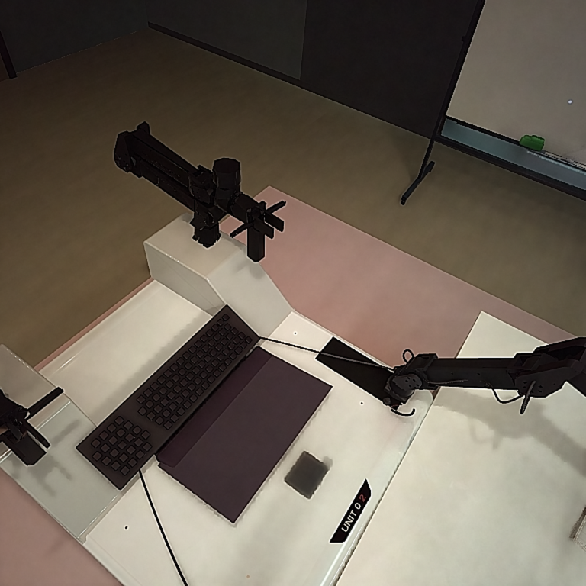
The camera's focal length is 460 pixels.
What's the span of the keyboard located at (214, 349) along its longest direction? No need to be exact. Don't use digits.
Forty-three centimetres
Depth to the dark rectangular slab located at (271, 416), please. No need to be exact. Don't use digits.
One hundred one centimetres
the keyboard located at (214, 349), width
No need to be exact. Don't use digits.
Twelve centimetres
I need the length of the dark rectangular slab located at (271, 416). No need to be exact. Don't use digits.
Thirty-five centimetres
